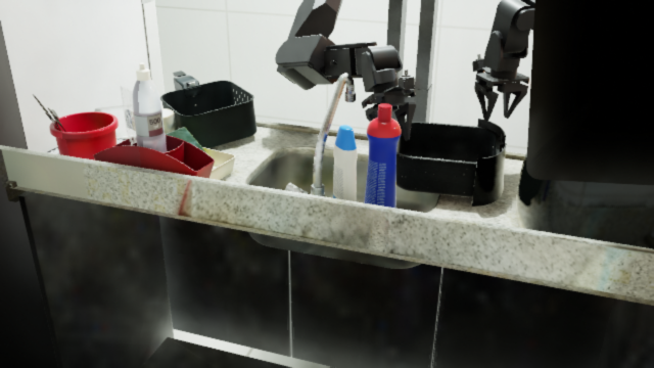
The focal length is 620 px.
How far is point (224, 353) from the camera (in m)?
2.006
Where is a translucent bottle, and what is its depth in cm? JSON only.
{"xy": [149, 123], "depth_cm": 121.8}
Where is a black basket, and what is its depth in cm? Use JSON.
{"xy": [218, 110], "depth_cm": 153.3}
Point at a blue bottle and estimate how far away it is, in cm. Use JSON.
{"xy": [381, 166], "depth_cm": 118.0}
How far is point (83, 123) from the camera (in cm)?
146.9
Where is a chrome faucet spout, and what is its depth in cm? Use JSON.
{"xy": [326, 126], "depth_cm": 118.3}
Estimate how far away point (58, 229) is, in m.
1.491
